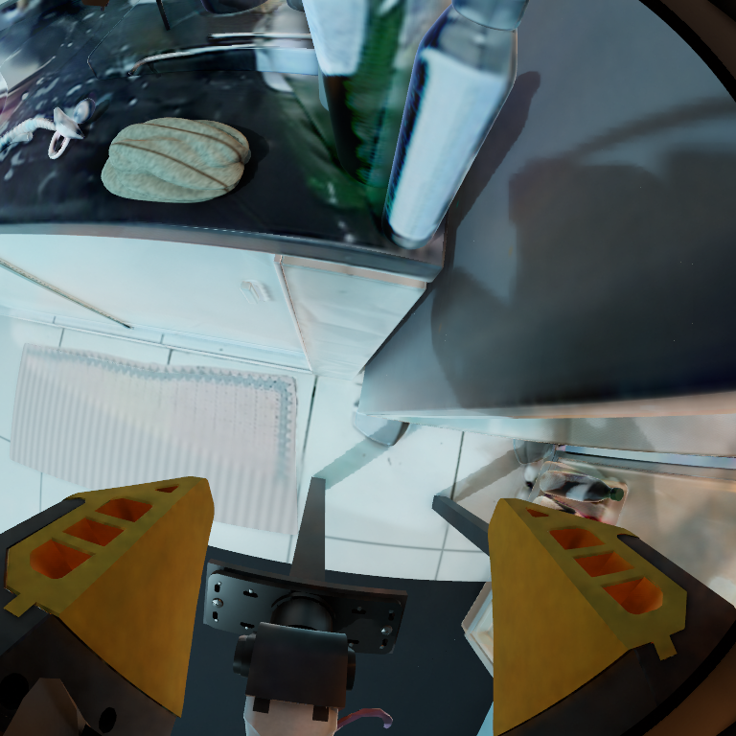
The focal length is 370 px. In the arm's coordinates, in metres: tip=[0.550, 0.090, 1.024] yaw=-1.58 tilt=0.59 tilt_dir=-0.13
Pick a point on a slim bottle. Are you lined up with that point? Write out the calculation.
Slim bottle: pixel (472, 57)
Going straight down, the gripper lands at: (328, 420)
Gap right in the image ≈ 0.028 m
Gap up in the image ≈ 0.141 m
Image right, in the arm's axes = (cos(yaw), sin(yaw)) = (cos(-1.58), sin(-1.58)) = (-0.009, -1.000)
Image up, in the arm's axes = (-sin(yaw), cos(yaw)) = (1.000, -0.009)
Move = gap right × image right + gap up × image up = 0.028 × (-0.009, -1.000) + 0.141 × (1.000, -0.009) = (0.141, -0.029) m
Target = tip + move = (0.550, 0.090) + (0.141, -0.029) = (0.691, 0.061) m
Distance to move = √(0.141² + (-0.029)²) = 0.144 m
Lined up (within 0.02 m)? 0.144 ≥ 0.02, so no
